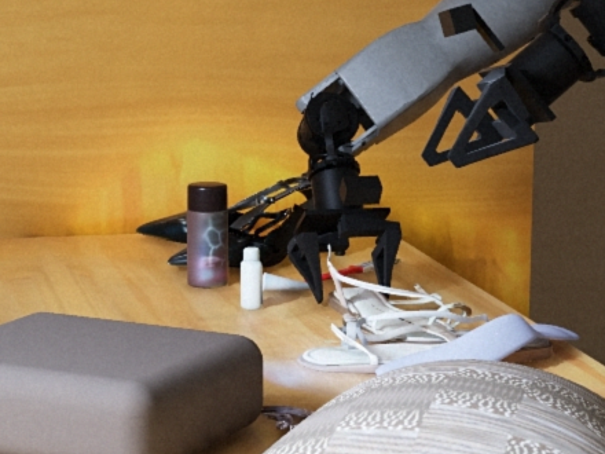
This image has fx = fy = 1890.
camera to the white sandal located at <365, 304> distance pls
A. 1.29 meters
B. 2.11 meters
B

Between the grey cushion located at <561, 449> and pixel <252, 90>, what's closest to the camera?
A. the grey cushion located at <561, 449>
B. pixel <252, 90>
A

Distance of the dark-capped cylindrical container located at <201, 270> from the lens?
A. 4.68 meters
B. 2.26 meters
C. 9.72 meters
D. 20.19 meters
B

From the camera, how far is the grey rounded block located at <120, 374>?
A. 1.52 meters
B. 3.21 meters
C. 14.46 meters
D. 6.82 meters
A

